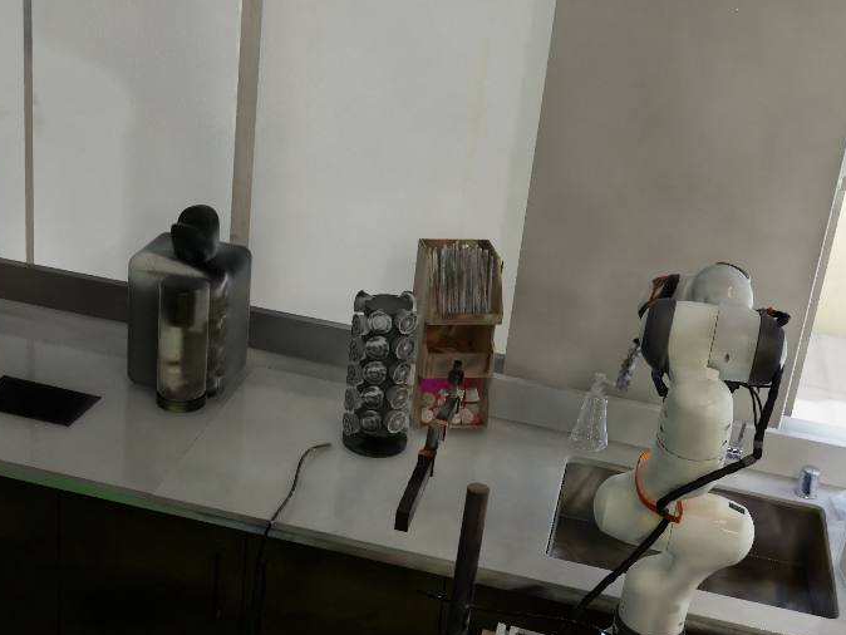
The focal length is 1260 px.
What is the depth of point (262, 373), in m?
3.07
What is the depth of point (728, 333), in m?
1.86
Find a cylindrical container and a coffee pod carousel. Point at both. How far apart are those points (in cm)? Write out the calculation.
Cylindrical container: pixel (186, 367), depth ≈ 280.7 cm
Coffee pod carousel: pixel (377, 348), depth ≈ 265.5 cm
Gap in the image plane ≈ 43.3 cm
Depth gap = 280.7 − 265.5 = 15.2 cm
Distance = √(gap in the image plane² + depth gap²) = √(43.3² + 15.2²) = 45.9 cm
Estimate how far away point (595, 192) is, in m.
2.76
